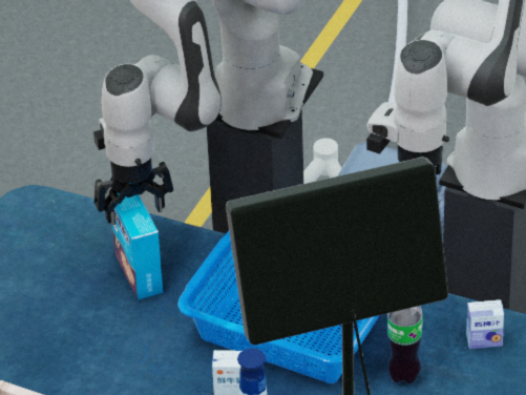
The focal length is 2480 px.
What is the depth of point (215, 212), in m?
4.98
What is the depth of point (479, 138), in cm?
456.4
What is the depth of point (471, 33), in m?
4.42
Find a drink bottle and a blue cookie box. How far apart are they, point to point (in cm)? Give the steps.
Drink bottle: at (405, 360), depth ≈ 448.6 cm
Blue cookie box: at (128, 233), depth ≈ 460.0 cm
Offset in the image plane ≈ 56.0 cm
Depth offset = 460.0 - 448.6 = 11.4 cm
Total distance = √(offset in the image plane² + depth offset²) = √(56.0² + 11.4²) = 57.1 cm
